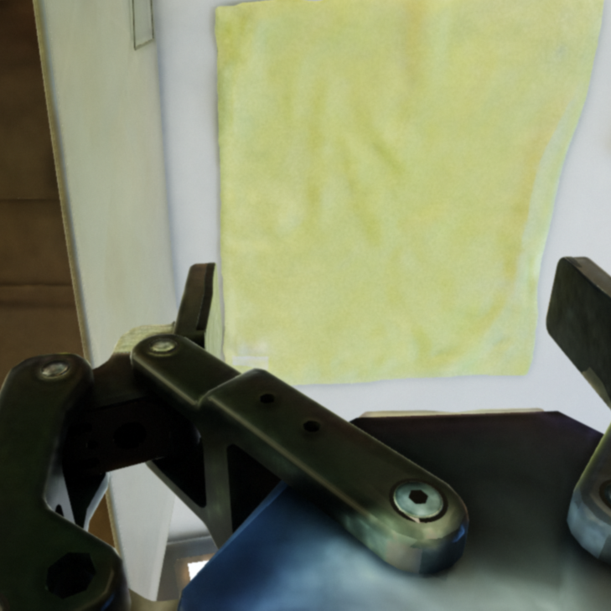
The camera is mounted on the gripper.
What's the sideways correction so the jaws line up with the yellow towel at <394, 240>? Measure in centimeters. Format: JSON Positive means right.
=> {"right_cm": 8.7}
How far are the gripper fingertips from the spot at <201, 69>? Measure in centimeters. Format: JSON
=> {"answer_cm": 40.2}
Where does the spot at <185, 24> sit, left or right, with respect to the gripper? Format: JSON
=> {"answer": "left"}
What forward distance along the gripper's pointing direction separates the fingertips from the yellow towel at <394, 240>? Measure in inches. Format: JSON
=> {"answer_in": 15.0}
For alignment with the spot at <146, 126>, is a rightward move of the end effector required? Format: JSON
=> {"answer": false}
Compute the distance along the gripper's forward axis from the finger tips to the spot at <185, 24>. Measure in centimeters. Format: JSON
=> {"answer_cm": 39.3}
